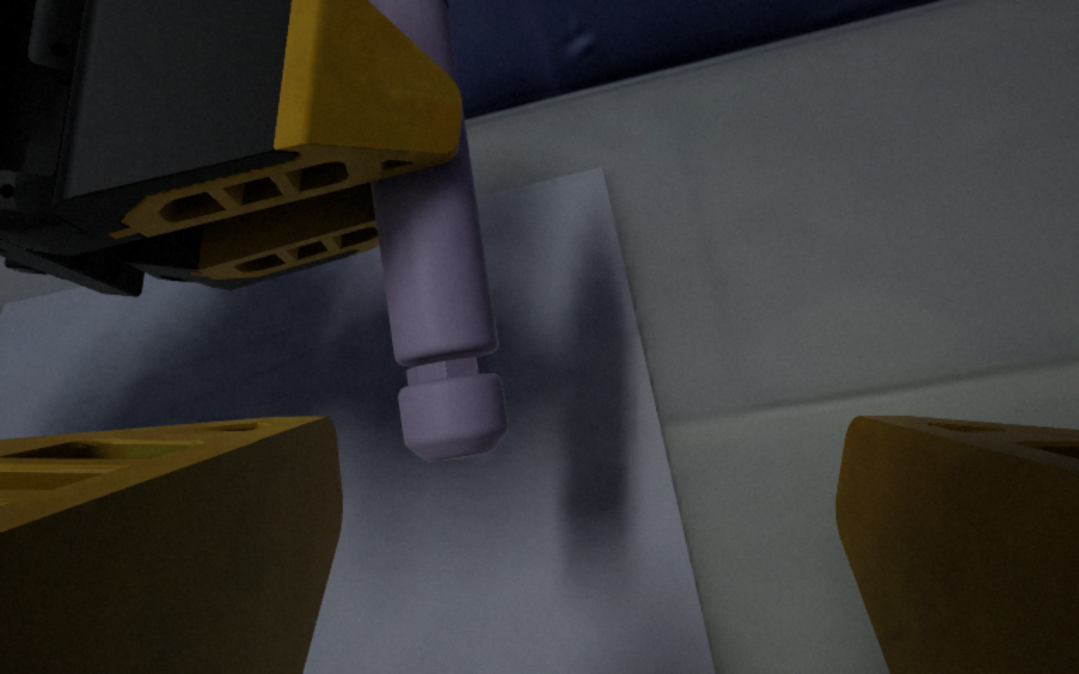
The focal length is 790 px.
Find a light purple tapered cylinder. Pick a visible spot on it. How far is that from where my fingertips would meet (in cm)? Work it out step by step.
Where the fingertips would meet: pixel (585, 462), depth: about 9.0 cm
Light purple tapered cylinder: pixel (413, 238), depth: about 15.6 cm
Forward = object depth - fingertip depth = 15.6 - 9.0 = 6.6 cm
Right of the fingertips: about -3.0 cm
Down from the fingertips: about -3.4 cm
Distance = sqrt(forward^2 + right^2 + down^2) = sqrt(6.6^2 + (-3.0)^2 + (-3.4)^2) = 8.0 cm
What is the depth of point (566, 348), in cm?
27.9
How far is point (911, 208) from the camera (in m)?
0.282
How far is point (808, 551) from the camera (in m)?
0.221
